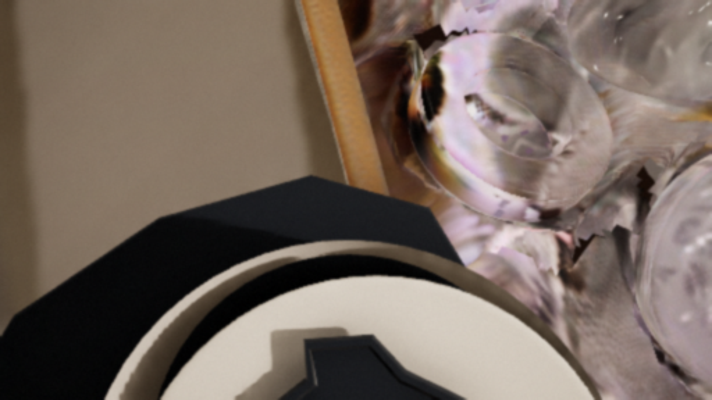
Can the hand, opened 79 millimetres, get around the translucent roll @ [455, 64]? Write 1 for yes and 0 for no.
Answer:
1
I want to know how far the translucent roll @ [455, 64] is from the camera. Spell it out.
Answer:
Two hundred thirty-nine millimetres.
